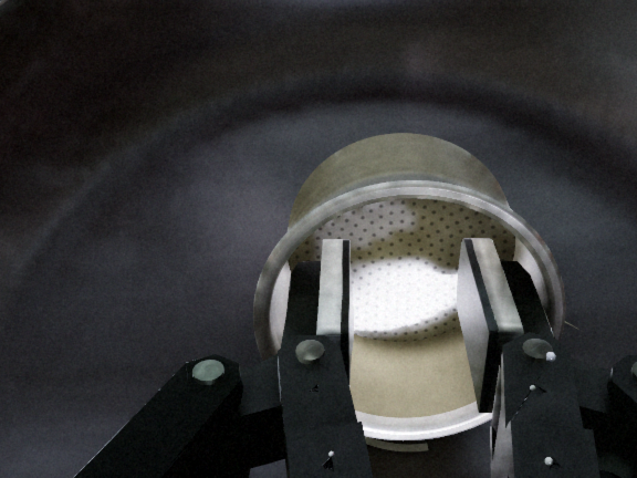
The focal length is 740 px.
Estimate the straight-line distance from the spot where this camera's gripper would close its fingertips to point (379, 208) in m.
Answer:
0.018

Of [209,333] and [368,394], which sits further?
[209,333]

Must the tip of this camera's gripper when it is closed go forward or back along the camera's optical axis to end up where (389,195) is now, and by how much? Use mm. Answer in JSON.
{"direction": "back", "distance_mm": 34}

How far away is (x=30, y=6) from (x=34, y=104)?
0.032 meters

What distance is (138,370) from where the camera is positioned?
8.71 inches

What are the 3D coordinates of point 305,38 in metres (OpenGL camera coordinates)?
(-0.005, 0.079, -0.292)

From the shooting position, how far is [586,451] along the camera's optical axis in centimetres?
11.0

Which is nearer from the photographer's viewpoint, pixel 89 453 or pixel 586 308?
pixel 89 453

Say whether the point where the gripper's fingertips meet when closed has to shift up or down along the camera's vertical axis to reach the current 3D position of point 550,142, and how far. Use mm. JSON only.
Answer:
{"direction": "up", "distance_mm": 44}

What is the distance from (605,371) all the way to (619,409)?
0.035 feet

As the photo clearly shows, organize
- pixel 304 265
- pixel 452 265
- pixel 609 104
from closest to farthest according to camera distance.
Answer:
pixel 304 265 → pixel 452 265 → pixel 609 104

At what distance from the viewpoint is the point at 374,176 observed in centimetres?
16.2

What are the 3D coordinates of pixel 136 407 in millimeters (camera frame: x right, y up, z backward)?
(-52, -48, -214)

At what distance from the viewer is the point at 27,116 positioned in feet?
0.824

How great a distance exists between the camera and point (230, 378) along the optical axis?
0.132 meters

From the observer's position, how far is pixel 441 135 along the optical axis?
10.81 inches

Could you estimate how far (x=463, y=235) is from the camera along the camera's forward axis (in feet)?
0.620

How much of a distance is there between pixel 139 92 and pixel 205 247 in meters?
0.069

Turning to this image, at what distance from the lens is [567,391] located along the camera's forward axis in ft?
0.419

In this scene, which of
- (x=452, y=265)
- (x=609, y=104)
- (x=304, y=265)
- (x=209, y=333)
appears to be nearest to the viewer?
(x=304, y=265)

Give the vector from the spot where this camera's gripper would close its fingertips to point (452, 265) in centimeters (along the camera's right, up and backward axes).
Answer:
(1.5, 0.1, -1.3)

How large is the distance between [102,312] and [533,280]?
13.3 cm

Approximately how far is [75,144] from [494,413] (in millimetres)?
181

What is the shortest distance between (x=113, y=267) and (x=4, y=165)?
1.92 inches

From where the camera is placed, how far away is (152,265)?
24.3cm

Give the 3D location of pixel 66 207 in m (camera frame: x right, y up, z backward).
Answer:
(-0.086, 0.011, -0.256)

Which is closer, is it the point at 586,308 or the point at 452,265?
the point at 452,265
